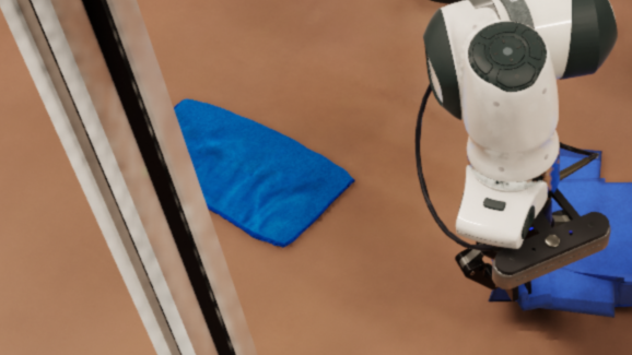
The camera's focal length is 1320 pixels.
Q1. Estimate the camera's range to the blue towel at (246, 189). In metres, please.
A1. approx. 1.76 metres

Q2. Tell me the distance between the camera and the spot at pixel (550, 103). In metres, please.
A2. approx. 1.17 metres

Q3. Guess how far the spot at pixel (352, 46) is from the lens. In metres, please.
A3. approx. 1.91 metres

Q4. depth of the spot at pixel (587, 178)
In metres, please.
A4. approx. 1.69 metres

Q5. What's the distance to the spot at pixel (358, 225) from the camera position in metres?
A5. approx. 1.70 metres

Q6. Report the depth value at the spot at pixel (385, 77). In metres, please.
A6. approx. 1.86 metres

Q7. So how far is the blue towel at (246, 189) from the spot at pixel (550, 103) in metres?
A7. approx. 0.67 metres

